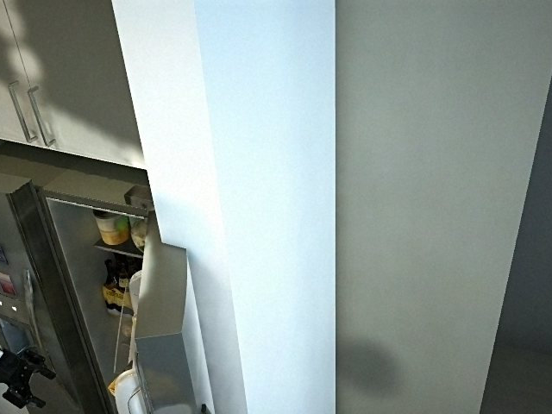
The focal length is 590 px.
depth to the surface at (368, 203) (m): 2.09
depth diff the surface at (191, 285) - the refrigerator door at (163, 319) (m): 0.20
the surface at (396, 254) observed depth (m): 2.16
the refrigerator door at (163, 319) distance from the pink magnet at (5, 282) (m): 1.02
front-most of the pink magnet at (5, 282), the surface at (353, 413): pink magnet at (5, 282)
camera range to the surface at (483, 382) (m): 2.32
